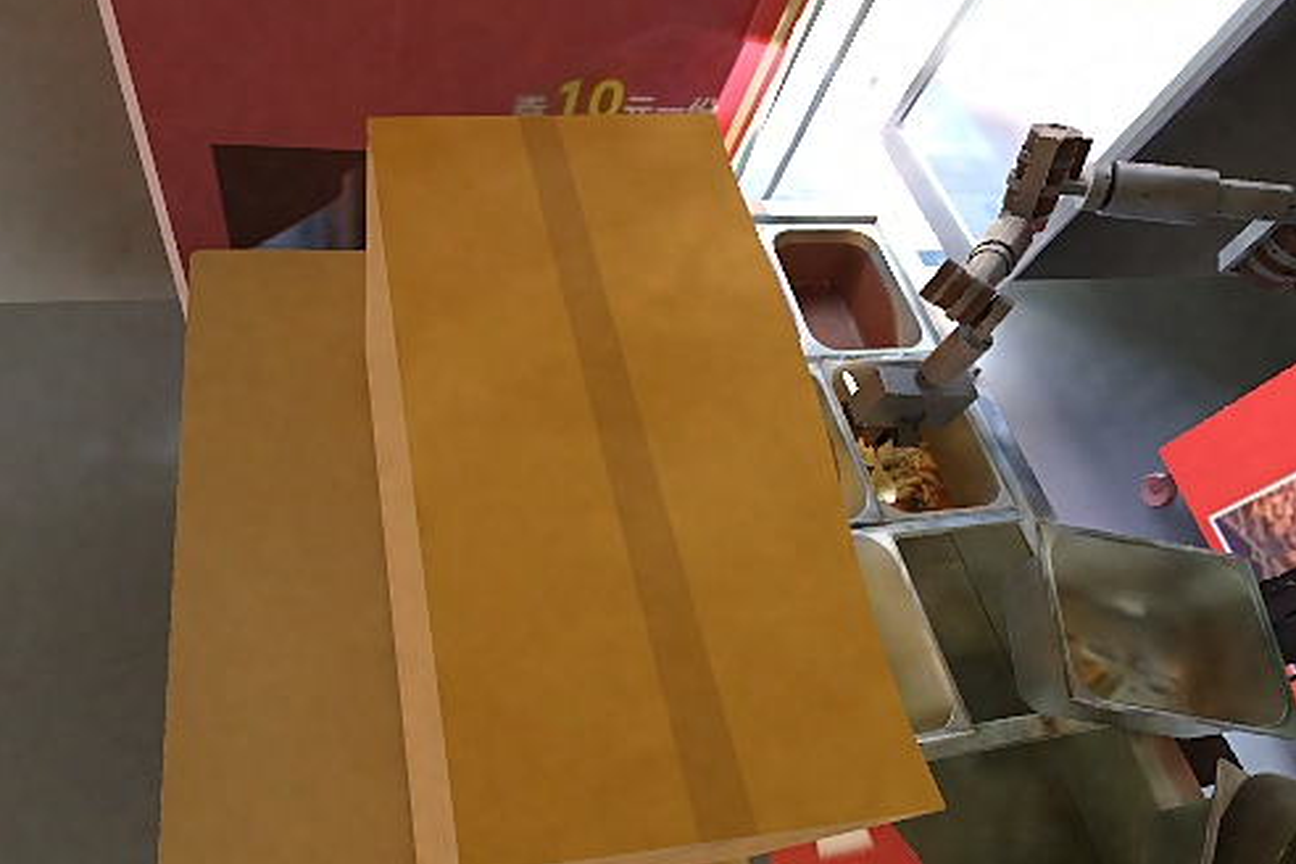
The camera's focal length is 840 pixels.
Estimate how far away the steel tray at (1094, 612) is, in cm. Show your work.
Real size ≈ 27.7 cm
Opposite edges: (1143, 732), (1175, 542)
Size in the image = √((1175 − 1143)² + (732 − 542)²) = 193 px
Distance = focal length × real size / size in the image = 840 × 27.7 / 193 = 120.6 cm
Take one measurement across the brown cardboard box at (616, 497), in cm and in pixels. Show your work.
Real size ≈ 50.5 cm
Opposite edges: (382, 521), (837, 476)
Size in the image = √((837 − 382)² + (521 − 476)²) = 457 px
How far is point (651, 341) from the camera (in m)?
0.898
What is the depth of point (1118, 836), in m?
1.258
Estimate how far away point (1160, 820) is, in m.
1.128
